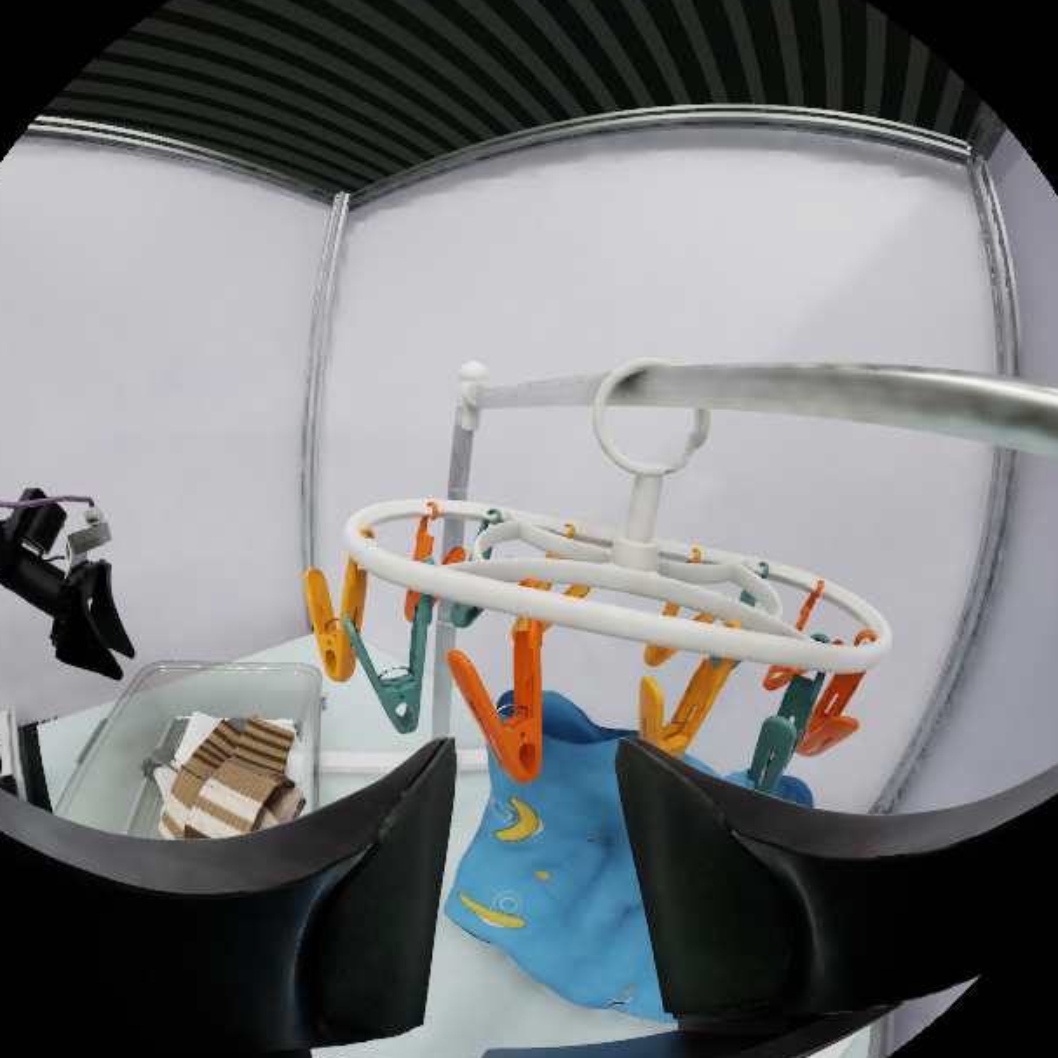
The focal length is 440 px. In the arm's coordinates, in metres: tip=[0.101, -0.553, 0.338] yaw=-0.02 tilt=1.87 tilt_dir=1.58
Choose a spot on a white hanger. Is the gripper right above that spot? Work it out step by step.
White hanger: at (642, 565)
Going straight down, the gripper lands at: (480, 1038)
Gap right in the picture ≈ 0.054 m
Gap up in the picture ≈ 0.107 m
Picture right, in the arm's axes = (cos(yaw), sin(yaw)) = (cos(-0.02), sin(-0.02)) = (1.000, -0.020)
Picture up, in the arm's axes = (-sin(yaw), cos(yaw)) = (0.020, 1.000)
Move = gap right × picture right + gap up × picture up = 0.054 × (1.000, -0.020) + 0.107 × (0.020, 1.000) = (0.056, 0.106) m
Target = tip + move = (0.101, -0.553) + (0.056, 0.106) = (0.157, -0.447) m
Distance to move = √(0.056² + 0.106²) = 0.120 m
Lined up (within 0.02 m)? 0.120 ≥ 0.02, so no
